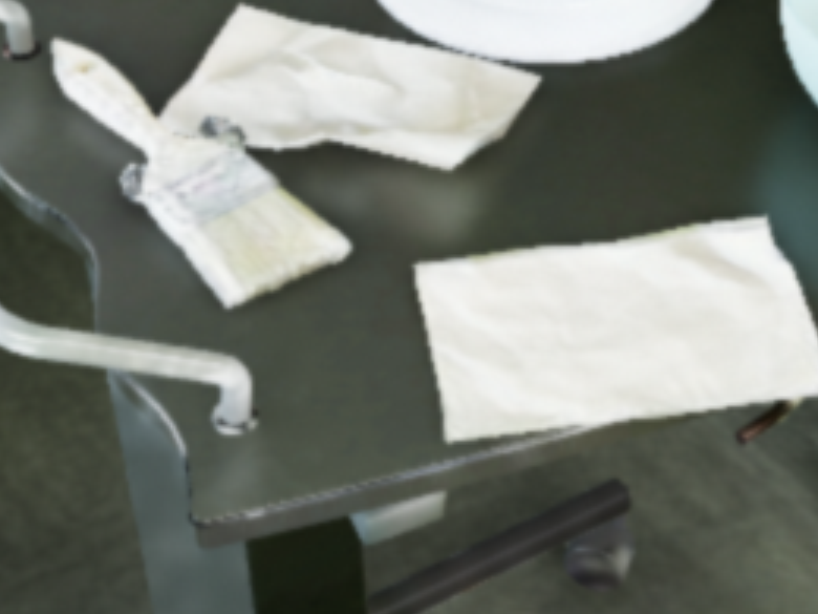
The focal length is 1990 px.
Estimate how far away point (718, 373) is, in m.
0.832
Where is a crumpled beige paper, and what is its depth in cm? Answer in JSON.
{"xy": [350, 86], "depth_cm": 97.0}
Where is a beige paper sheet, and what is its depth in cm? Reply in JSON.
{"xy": [511, 338], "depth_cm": 84.6}
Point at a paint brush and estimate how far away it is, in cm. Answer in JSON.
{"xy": [212, 218], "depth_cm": 88.9}
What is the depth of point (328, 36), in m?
0.997
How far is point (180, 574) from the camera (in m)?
1.101
